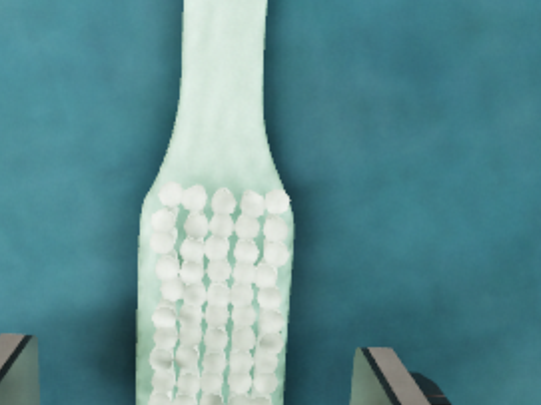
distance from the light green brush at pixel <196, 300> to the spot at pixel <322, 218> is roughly 0.037 m
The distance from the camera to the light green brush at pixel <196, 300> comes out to 0.149 m.
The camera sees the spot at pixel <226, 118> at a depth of 0.157 m.
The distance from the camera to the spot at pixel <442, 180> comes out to 0.168 m.
